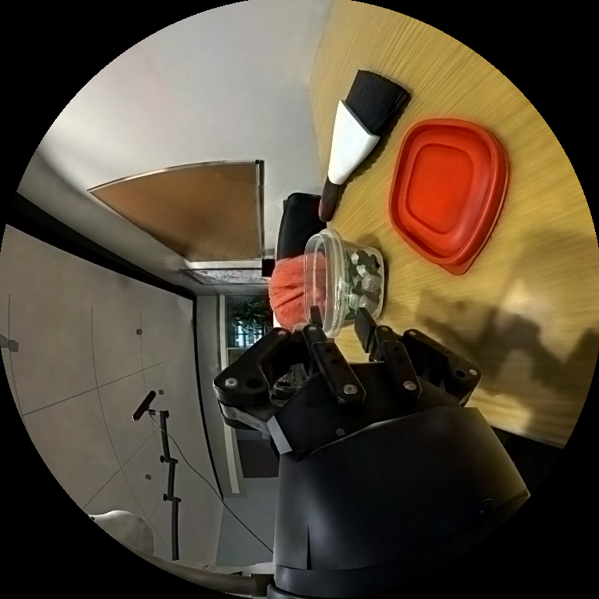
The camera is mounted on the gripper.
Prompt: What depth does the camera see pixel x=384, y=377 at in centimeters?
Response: around 8.6 centimeters

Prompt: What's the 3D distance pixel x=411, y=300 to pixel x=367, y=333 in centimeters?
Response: around 7.0 centimeters

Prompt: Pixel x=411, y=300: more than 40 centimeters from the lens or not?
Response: no

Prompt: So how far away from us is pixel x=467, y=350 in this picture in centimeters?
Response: around 10.8 centimeters

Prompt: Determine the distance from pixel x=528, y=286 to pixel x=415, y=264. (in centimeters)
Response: around 10.7 centimeters

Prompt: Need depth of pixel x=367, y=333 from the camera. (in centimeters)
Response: around 13.9 centimeters

